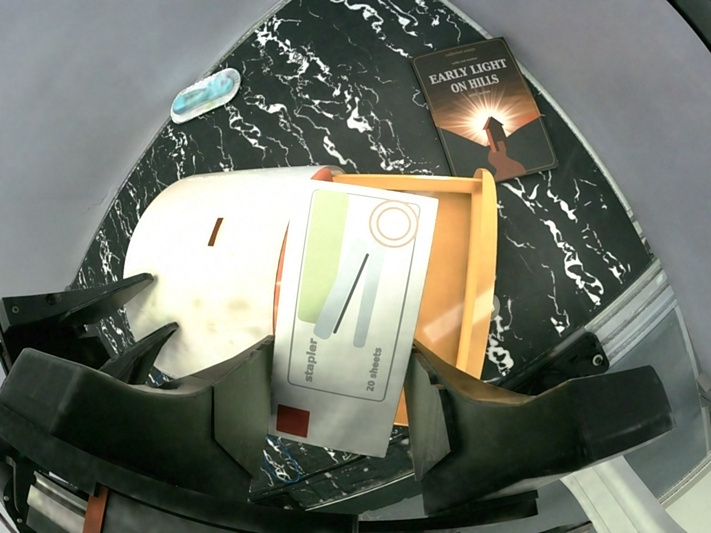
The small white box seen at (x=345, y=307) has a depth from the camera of 12 cm.
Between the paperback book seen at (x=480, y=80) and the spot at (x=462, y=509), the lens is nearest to the spot at (x=462, y=509).
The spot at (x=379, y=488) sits 46 cm from the camera.
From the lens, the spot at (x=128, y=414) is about 4 cm away.
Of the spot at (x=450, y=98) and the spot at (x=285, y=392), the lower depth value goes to the spot at (x=285, y=392).
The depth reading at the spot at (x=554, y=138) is 35 cm.
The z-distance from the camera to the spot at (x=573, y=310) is 36 cm.
